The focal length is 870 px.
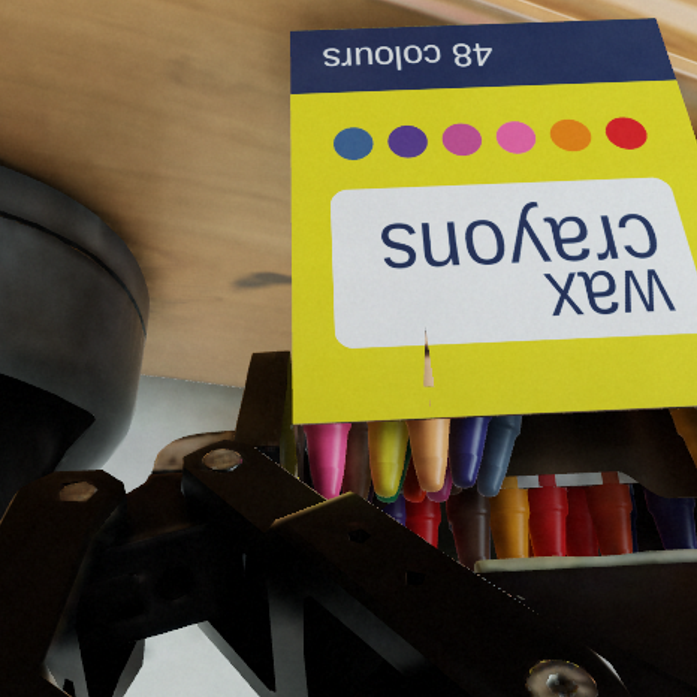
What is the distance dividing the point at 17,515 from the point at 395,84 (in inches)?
3.88

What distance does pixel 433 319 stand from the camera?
13.4 centimetres

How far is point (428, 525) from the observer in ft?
0.47

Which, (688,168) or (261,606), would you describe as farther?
(688,168)

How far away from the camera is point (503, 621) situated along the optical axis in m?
0.08

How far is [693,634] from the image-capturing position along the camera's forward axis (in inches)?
3.40

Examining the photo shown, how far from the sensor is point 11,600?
0.09m

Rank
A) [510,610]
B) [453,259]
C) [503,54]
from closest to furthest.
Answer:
[510,610]
[453,259]
[503,54]

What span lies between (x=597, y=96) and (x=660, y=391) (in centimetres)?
5.8

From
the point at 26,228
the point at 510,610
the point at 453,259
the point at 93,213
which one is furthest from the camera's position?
the point at 93,213

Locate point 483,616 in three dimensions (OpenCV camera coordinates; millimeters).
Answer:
(12, 25, 80)

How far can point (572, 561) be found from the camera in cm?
9.9

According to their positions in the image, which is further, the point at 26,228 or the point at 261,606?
the point at 26,228

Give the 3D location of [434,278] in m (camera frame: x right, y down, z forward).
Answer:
(0.014, -0.011, 0.138)

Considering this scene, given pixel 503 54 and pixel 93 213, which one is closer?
pixel 503 54

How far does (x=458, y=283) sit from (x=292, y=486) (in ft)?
0.15

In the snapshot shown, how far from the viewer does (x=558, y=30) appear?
163 millimetres

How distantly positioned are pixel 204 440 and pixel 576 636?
0.213 ft

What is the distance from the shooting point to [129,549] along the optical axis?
0.355 feet

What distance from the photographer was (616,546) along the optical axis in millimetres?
140

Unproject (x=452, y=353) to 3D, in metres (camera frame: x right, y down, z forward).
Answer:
(0.016, 0.001, 0.132)

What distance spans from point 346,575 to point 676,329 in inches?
2.92

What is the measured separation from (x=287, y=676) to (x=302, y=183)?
0.08 m
